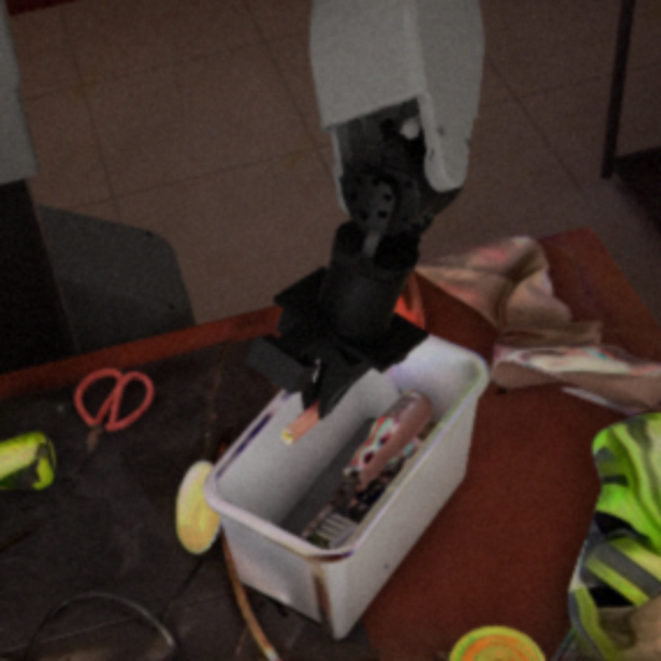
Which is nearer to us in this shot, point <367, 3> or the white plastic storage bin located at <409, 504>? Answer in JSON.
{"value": "point <367, 3>"}
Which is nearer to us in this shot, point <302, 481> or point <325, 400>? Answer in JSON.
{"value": "point <325, 400>"}
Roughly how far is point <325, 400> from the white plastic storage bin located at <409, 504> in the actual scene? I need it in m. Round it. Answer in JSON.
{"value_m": 0.14}
